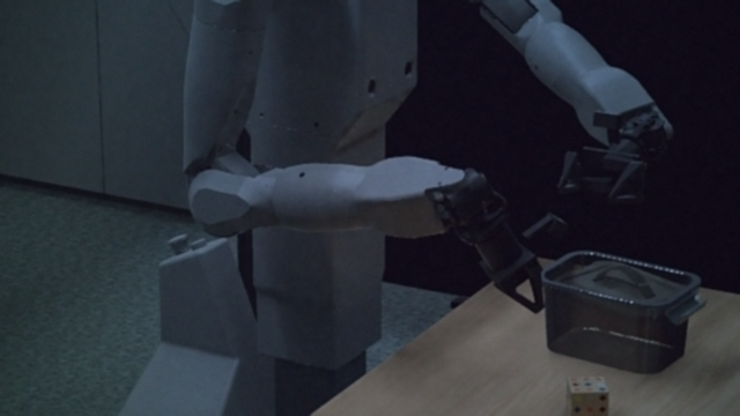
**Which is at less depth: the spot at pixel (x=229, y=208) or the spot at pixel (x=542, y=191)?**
the spot at pixel (x=229, y=208)

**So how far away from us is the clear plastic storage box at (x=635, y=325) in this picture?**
11.5ft

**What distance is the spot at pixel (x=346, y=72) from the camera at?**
11.7ft

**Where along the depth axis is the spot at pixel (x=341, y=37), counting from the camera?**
11.7ft

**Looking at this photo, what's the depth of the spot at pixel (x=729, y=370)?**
11.7ft

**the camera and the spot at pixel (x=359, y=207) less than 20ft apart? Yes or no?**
yes

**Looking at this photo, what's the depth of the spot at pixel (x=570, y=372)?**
11.6ft

